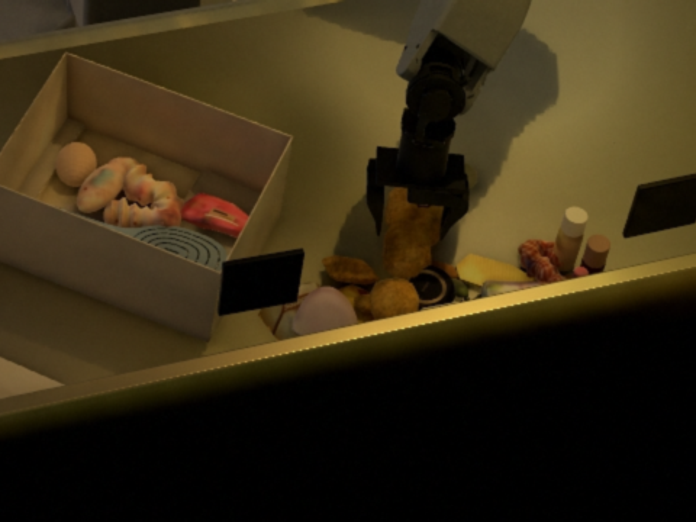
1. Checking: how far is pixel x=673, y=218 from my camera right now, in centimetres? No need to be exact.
253
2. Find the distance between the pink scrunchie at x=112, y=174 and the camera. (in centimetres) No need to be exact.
270
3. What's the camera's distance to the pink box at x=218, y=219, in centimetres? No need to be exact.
268
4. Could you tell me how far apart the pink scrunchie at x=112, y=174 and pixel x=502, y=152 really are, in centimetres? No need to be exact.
50
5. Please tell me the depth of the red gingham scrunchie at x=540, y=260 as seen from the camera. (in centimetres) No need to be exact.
273
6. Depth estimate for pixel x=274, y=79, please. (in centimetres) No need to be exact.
290
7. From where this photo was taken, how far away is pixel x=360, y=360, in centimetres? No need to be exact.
258
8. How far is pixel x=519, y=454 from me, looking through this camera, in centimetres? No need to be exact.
292
